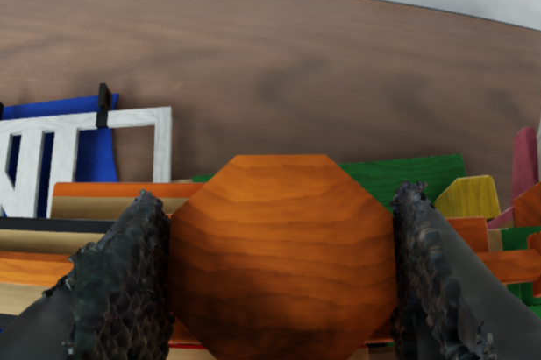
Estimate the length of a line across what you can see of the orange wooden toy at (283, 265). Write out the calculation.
True size ~ 4.3 cm
Opposite edges: (168, 265), (395, 265)
Size in pixels = 395 - 168 = 227 px
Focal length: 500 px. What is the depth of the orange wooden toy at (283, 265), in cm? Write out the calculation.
Depth = focal length * true size / size in pixels = 500 * 4.3 / 227 = 9.5 cm
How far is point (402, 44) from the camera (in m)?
0.360
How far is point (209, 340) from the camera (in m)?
0.087
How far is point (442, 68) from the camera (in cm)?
35.2
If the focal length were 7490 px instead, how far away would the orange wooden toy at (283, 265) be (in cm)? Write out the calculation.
Depth = focal length * true size / size in pixels = 7490 * 4.3 / 227 = 141.9 cm
